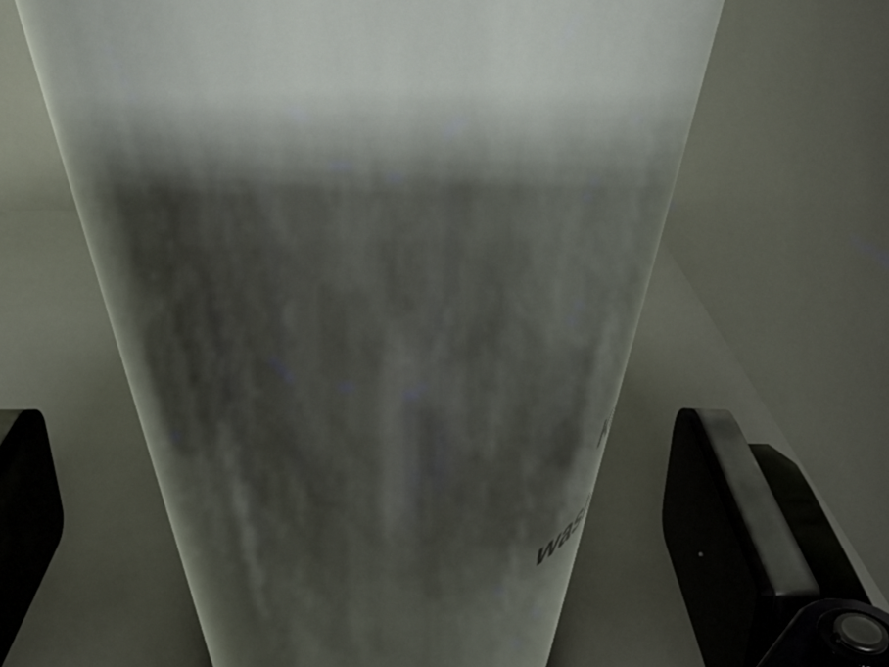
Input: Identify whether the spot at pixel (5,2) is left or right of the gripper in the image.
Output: Left.
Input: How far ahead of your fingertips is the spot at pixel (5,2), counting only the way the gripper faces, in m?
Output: 0.185 m.
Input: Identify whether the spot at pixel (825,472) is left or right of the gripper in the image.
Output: Right.
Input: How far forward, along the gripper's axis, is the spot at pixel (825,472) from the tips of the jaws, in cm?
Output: 4.3 cm.
